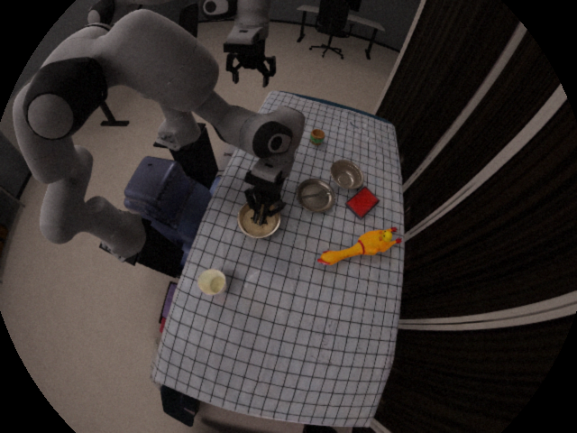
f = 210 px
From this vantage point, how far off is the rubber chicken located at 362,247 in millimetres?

623 mm.

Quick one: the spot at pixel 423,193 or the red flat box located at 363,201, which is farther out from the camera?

The spot at pixel 423,193.

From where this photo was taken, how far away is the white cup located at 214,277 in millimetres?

577 mm.

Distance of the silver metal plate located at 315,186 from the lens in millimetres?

752 mm.

